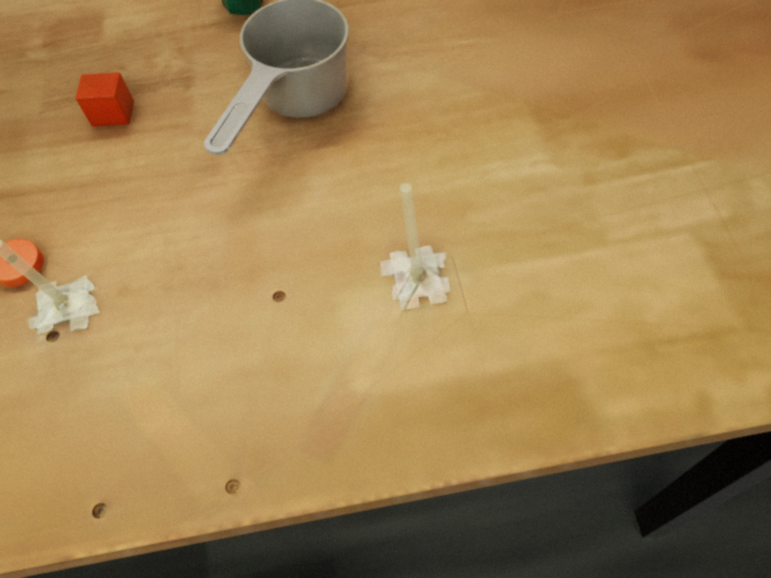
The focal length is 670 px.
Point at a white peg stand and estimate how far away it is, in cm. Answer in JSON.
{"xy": [61, 310], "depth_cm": 47.4}
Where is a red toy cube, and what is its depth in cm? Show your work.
Location: (106, 92)
Edges: (76, 101), (132, 97)
Apparent size = √((132 − 76)² + (101 − 97)²) = 56 px
Actual size ≈ 4.6 cm
Distance = focal length × actual size ÷ apparent size = 670 × 4.6 ÷ 56 = 55.0 cm
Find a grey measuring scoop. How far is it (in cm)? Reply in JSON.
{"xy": [312, 77], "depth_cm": 51.8}
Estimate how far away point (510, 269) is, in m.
0.479
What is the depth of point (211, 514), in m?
0.403
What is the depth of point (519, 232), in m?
0.494
